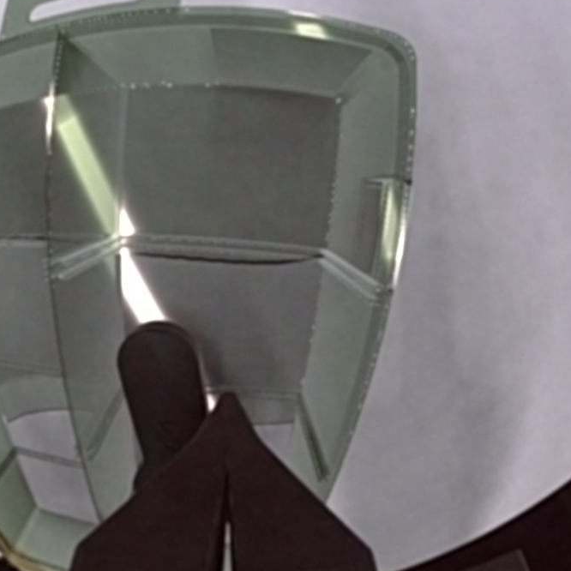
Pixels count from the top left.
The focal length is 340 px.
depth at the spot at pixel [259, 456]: 6.3 cm
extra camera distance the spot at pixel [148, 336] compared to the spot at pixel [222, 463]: 2.9 cm
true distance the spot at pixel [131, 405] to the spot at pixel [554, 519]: 112.5 cm
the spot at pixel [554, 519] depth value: 57.8 cm
